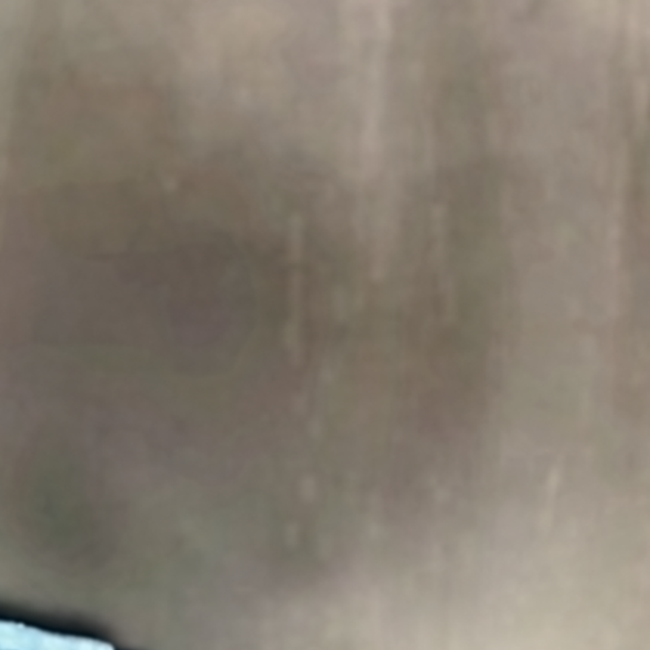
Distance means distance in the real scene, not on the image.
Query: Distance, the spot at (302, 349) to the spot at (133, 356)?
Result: Somewhere around 5.6 centimetres.
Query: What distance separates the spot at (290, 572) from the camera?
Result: It's 16.2 centimetres away.
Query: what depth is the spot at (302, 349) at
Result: That's 16.2 centimetres.
